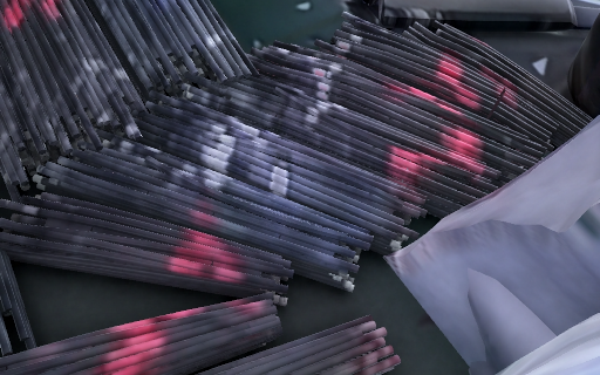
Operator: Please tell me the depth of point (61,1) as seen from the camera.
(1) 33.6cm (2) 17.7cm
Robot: 1
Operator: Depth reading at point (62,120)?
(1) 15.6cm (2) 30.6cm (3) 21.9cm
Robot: 2
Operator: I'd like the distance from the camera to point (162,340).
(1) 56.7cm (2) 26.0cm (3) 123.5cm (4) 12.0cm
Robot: 2
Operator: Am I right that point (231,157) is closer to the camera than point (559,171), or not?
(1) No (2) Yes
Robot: 1
